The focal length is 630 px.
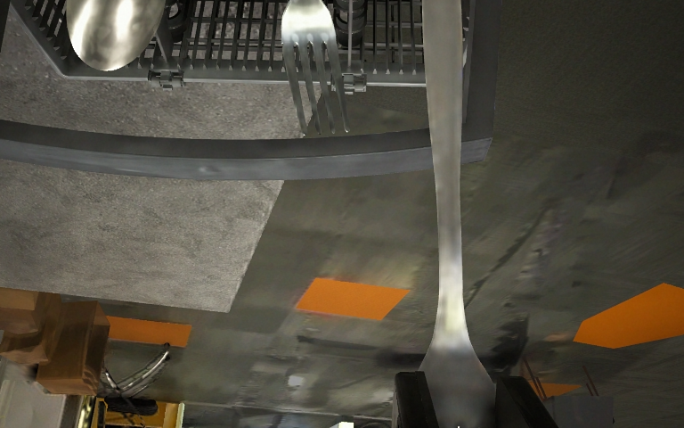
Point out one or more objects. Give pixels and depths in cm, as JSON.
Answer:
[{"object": "utensil holder", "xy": [366, 159], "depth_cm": 23.1}]

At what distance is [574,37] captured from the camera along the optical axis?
1830mm

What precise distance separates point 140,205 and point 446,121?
60.9 centimetres

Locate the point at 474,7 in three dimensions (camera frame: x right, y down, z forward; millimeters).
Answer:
(55, -86, 263)

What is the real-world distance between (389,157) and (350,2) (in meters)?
0.11

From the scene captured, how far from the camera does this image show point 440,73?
20.4 centimetres

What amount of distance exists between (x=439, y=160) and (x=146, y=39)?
15.9cm

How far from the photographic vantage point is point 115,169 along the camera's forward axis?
0.24m

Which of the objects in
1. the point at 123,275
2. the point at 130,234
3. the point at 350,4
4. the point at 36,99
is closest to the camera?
the point at 350,4

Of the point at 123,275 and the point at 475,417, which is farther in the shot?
the point at 123,275

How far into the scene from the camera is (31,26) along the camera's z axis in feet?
1.03

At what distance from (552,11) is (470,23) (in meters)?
1.63

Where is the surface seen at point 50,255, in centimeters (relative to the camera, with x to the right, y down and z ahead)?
(-41.0, 5.8, 88.8)

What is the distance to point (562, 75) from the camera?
6.491 feet

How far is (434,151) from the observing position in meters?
0.19

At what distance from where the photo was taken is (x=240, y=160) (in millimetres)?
228

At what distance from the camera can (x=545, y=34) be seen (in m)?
1.82

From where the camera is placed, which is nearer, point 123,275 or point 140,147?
point 140,147
